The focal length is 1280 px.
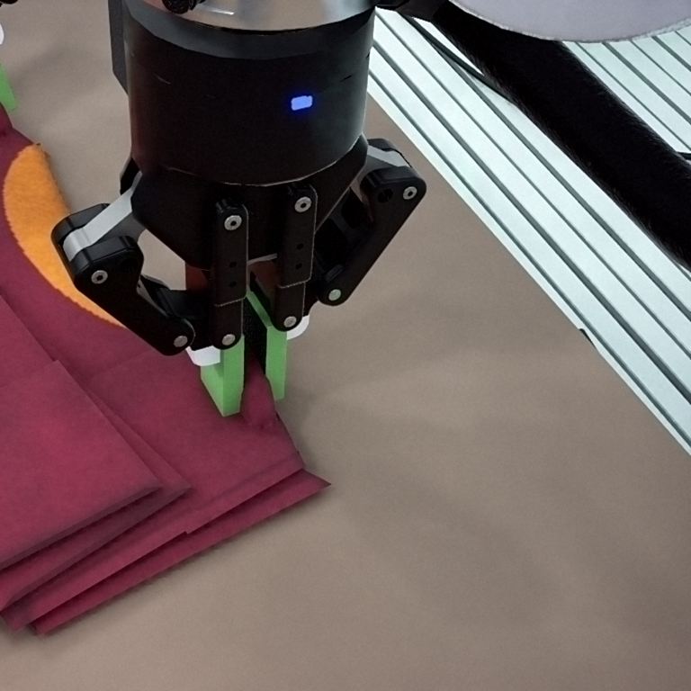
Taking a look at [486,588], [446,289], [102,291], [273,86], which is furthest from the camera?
[446,289]

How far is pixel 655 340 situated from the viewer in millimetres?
723

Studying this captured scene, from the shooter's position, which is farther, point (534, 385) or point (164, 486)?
point (534, 385)

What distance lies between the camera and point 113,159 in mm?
609

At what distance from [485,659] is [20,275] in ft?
0.83

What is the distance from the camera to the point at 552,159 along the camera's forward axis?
832mm

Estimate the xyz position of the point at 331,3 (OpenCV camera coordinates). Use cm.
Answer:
(-0.4, -9.1, 33.9)

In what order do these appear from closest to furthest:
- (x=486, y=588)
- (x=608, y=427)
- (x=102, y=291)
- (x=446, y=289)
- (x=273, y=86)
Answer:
(x=273, y=86), (x=102, y=291), (x=486, y=588), (x=608, y=427), (x=446, y=289)

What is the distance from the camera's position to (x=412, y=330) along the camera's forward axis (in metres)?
0.54

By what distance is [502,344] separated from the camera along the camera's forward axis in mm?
541

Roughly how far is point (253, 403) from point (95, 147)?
198 mm

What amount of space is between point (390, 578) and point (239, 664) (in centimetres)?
6.3

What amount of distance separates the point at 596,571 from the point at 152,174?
0.21 m

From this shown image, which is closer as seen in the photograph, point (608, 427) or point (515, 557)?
point (515, 557)

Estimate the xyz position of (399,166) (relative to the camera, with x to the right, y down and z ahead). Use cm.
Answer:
(1.9, -6.3, 45.0)

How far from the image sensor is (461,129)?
0.85 m

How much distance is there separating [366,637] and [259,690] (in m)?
0.04

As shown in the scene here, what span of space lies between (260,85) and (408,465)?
0.18 metres

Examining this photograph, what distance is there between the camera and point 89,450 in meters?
0.46

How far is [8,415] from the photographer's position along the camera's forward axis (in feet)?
1.55

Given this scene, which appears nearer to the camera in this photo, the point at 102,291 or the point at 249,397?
the point at 102,291

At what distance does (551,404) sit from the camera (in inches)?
20.40

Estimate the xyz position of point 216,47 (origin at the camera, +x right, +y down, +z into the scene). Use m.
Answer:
(-0.036, -0.083, 0.355)
